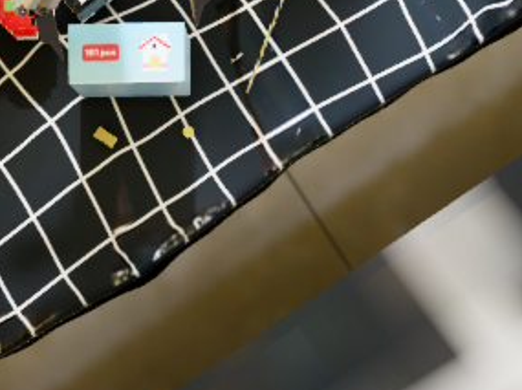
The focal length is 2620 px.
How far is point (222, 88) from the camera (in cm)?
185.4
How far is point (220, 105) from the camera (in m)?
1.85
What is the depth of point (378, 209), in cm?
257.6
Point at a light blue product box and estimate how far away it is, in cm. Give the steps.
Pixel: (136, 54)
Opposite edges: (68, 59), (190, 59)
Size in the image = 190 - 68 = 122 px
True size ~ 8.6 cm
Depth = focal length * true size / size in the image = 2620 * 8.6 / 122 = 184.7 cm
